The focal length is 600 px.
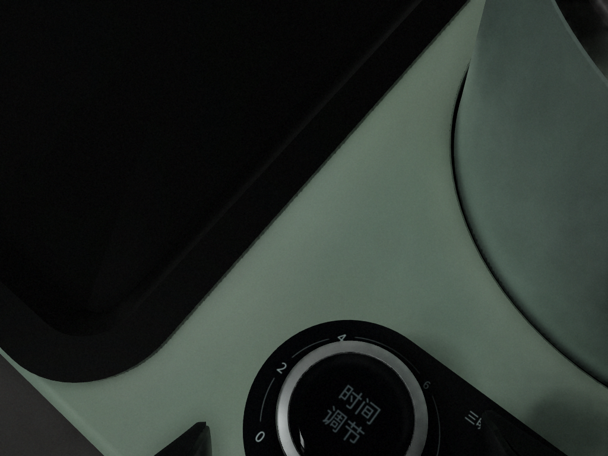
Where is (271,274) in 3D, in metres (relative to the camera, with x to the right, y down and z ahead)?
(-0.009, 0.013, 0.162)

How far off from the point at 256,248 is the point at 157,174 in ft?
0.144

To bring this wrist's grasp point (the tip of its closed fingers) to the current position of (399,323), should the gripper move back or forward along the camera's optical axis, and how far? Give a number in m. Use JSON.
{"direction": "forward", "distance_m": 0.032}

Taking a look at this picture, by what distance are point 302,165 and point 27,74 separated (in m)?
0.103

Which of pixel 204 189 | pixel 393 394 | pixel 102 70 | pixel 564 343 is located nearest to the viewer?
pixel 393 394

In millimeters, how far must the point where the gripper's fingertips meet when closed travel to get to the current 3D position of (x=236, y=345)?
43

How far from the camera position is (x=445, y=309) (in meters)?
0.156

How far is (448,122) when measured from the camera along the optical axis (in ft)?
0.588

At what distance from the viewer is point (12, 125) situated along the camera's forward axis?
7.71 inches

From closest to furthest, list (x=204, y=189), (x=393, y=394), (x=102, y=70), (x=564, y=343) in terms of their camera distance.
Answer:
(x=393, y=394) < (x=564, y=343) < (x=204, y=189) < (x=102, y=70)

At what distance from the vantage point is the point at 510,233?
141 millimetres

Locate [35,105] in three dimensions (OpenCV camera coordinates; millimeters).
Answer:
(-88, -40, 199)

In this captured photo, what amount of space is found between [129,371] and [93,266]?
0.120 ft

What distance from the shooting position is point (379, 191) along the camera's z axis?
0.171 metres

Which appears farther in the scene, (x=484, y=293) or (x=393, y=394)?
(x=484, y=293)

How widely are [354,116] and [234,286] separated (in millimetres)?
62

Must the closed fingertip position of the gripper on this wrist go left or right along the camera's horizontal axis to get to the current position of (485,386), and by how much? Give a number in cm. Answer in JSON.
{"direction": "right", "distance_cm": 3.6}

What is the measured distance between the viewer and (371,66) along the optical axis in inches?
7.38

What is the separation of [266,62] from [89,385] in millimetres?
115

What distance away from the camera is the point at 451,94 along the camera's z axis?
0.601 feet

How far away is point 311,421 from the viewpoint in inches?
4.97

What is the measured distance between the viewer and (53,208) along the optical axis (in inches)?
7.19

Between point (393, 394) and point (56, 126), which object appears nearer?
point (393, 394)

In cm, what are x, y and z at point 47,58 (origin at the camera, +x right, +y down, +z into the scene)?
(-8.7, -5.8, 20.7)

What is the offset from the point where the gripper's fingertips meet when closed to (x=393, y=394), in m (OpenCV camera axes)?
(0.011, -0.009, 0.004)

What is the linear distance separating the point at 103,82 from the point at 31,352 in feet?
0.304
